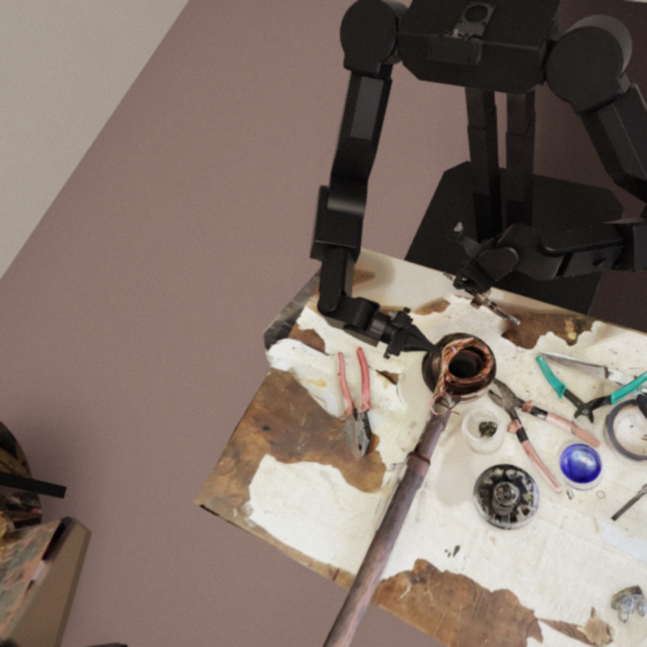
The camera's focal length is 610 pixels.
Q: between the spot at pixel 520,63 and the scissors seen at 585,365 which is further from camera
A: scissors seen at 585,365
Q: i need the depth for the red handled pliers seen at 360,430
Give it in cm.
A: 131.1
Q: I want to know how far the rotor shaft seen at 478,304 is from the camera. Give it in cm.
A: 123.3
